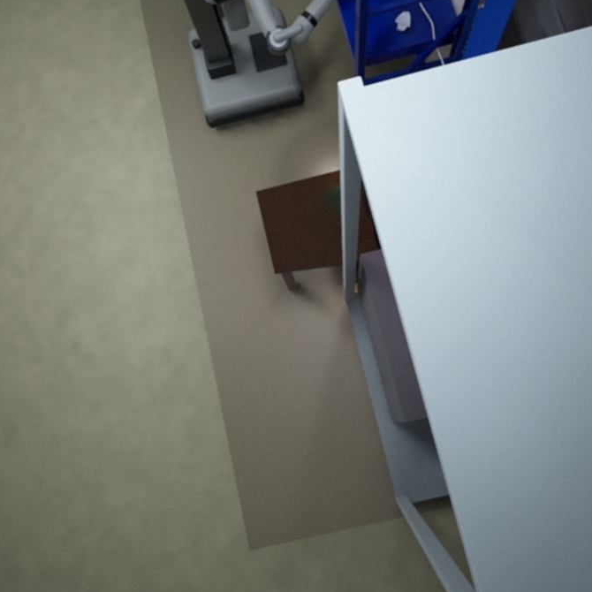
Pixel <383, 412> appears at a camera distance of 2.54 m.
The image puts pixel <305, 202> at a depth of 2.39 m.
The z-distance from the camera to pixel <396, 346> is 2.00 m.
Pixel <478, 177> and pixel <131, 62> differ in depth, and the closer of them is pixel <478, 177>.
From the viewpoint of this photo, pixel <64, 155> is 3.00 m away.
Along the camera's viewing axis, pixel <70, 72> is 3.09 m out.
